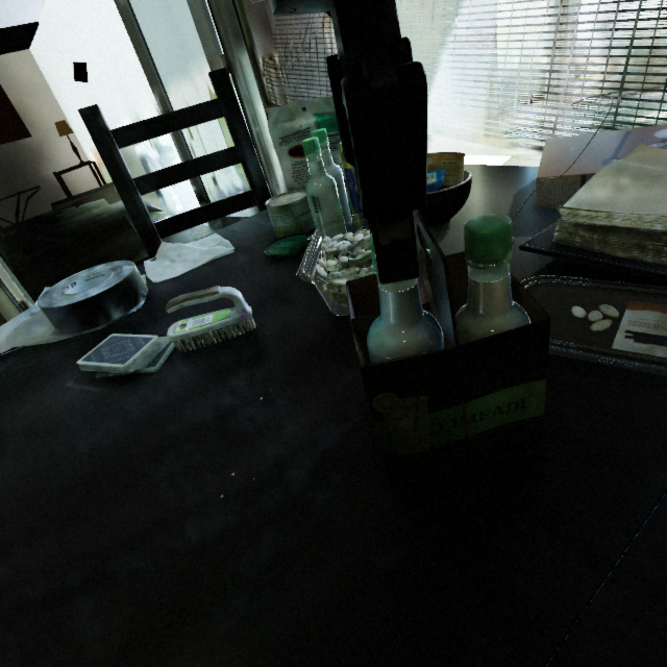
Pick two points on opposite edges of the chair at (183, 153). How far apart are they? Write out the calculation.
Real span: about 40.6 cm
Edge pixels: (113, 184), (246, 127)
Span in pixels = sqrt((246 - 113)^2 + (184 - 127)^2) = 145 px
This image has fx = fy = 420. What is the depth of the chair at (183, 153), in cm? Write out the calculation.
Depth = focal length * real span / span in pixels = 420 * 40.6 / 145 = 117.6 cm
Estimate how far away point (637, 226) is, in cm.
36.8
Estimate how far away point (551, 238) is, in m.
0.47
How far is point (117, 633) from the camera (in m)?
0.26
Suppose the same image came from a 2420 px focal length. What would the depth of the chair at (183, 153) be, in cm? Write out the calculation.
Depth = focal length * real span / span in pixels = 2420 * 40.6 / 145 = 677.6 cm
